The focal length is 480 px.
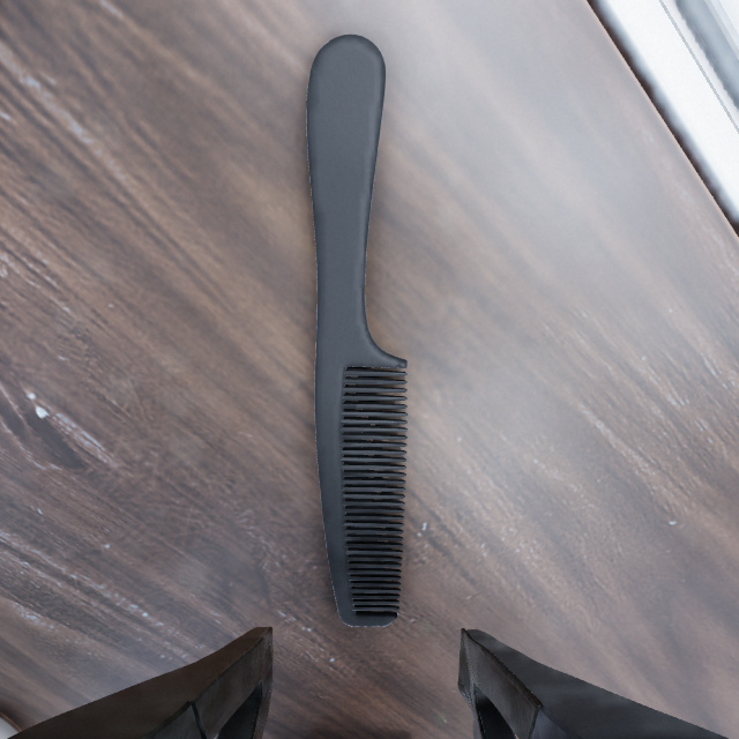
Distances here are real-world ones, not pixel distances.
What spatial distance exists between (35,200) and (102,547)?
4.62 inches

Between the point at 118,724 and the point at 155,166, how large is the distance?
119 millimetres

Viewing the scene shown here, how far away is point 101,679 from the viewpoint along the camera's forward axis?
197 mm

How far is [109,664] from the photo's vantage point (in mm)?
194

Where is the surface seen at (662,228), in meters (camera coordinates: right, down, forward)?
(0.079, -0.038, 0.129)

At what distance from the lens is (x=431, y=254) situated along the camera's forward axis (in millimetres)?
133

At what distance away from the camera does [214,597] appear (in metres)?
0.180

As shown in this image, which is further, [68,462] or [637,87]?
[68,462]

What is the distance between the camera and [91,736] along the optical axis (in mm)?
65

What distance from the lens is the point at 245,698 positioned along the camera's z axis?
10.7cm

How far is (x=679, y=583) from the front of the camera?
0.576 feet

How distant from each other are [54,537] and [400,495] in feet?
0.405

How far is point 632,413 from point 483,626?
0.099m

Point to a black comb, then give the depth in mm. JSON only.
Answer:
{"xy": [337, 117], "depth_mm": 116}

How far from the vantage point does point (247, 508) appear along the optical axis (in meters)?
0.165

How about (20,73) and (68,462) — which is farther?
(68,462)

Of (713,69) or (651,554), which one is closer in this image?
(713,69)

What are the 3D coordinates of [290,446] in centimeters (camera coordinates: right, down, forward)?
(-2.6, 2.5, 15.5)
